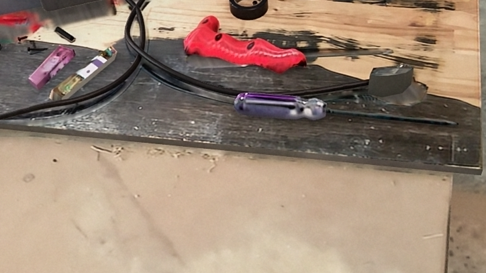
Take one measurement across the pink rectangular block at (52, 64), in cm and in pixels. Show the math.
Real span ≈ 6.4 cm
Edge pixels: (32, 85), (69, 48)
Span in pixels = sqrt((69 - 32)^2 + (85 - 48)^2) = 52 px
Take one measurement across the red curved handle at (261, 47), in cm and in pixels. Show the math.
Real span ≈ 14.1 cm
Edge pixels: (189, 32), (305, 57)
Span in pixels = sqrt((305 - 189)^2 + (57 - 32)^2) = 119 px
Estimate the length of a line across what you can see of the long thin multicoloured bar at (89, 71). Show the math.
Real span ≈ 9.6 cm
Edge pixels: (52, 99), (116, 51)
Span in pixels = sqrt((116 - 52)^2 + (99 - 51)^2) = 80 px
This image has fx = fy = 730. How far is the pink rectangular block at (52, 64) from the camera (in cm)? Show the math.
Distance = focal length * real span / span in pixels = 730 * 6.4 / 52 = 89.8 cm
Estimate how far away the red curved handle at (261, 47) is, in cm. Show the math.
Distance = focal length * real span / span in pixels = 730 * 14.1 / 119 = 86.5 cm
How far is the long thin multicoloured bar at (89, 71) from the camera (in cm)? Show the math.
Distance = focal length * real span / span in pixels = 730 * 9.6 / 80 = 87.6 cm
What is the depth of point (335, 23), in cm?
89.4
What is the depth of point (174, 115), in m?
0.815
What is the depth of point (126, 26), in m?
0.890
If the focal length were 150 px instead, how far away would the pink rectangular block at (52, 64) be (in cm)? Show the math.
Distance = focal length * real span / span in pixels = 150 * 6.4 / 52 = 18.5 cm
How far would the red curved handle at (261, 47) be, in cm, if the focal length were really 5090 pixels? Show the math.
Distance = focal length * real span / span in pixels = 5090 * 14.1 / 119 = 603.1 cm
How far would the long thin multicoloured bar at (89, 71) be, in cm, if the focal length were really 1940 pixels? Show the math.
Distance = focal length * real span / span in pixels = 1940 * 9.6 / 80 = 232.8 cm
